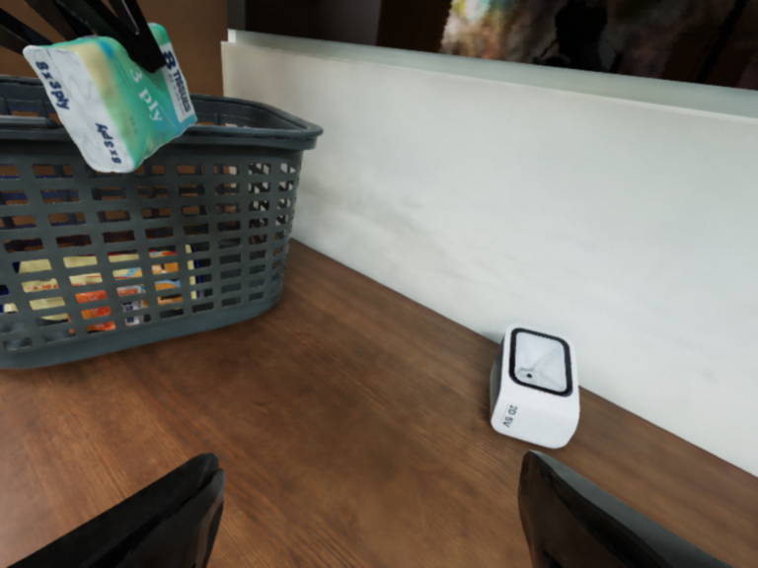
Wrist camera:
what sideways move puts the gripper in line with the green tissue pack @ x=104, y=95 (centimetres)? Tell me briefly.
Something like 11.6 cm left.
what sideways move puts the gripper in line with the grey plastic basket @ x=30, y=143 (centimetres)? Tell me briefly.
Something like 28.3 cm left.
what sideways move puts the gripper in line with point x=3, y=213 (centimetres)? Tell me briefly.
Something like 32.1 cm left.
what sideways move puts the gripper in line with point x=340, y=556 (centimetres)? Tell me briefly.
Something like 3.1 cm left.
What's the z-distance of the green tissue pack @ x=104, y=95 from the camera (centimetres)? Tell me briefly.
About 15.6 cm from the camera.
